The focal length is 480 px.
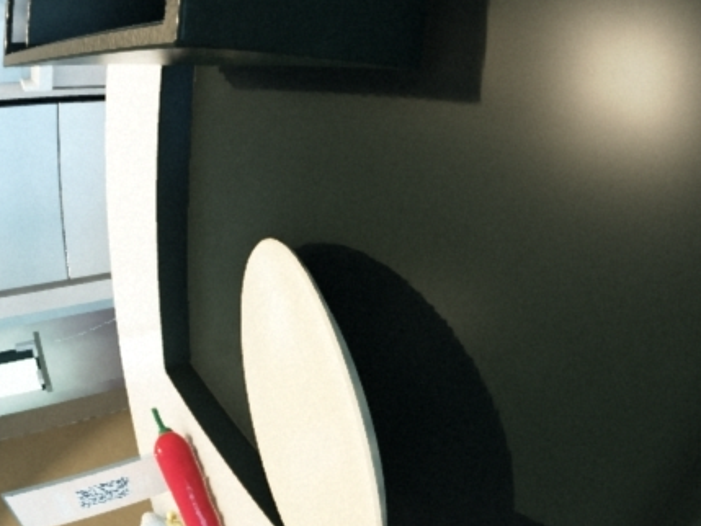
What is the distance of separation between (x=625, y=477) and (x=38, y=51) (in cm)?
17.4

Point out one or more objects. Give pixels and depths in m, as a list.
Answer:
- folded card [67, 503]: 0.338 m
- pale saucer [299, 425]: 0.151 m

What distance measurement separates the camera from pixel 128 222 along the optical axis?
347mm

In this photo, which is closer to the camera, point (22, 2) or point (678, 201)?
point (678, 201)

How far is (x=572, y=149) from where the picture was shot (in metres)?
0.08

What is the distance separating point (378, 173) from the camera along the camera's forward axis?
119 millimetres

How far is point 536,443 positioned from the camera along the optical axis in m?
0.10

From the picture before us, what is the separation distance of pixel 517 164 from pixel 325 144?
0.202ft

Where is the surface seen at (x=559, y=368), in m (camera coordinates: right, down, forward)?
(0.042, 0.022, 0.089)

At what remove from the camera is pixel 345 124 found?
125 mm

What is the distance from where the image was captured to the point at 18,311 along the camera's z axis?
130.0 cm

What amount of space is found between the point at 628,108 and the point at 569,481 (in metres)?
0.08

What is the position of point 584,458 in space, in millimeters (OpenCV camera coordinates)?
(49, 42, 87)

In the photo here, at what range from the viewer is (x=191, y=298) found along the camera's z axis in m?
0.24

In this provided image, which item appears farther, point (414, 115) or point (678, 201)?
point (414, 115)

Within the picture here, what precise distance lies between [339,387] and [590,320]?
59 millimetres

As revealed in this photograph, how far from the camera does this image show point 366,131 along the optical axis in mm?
119

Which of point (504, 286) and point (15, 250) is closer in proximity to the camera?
point (504, 286)
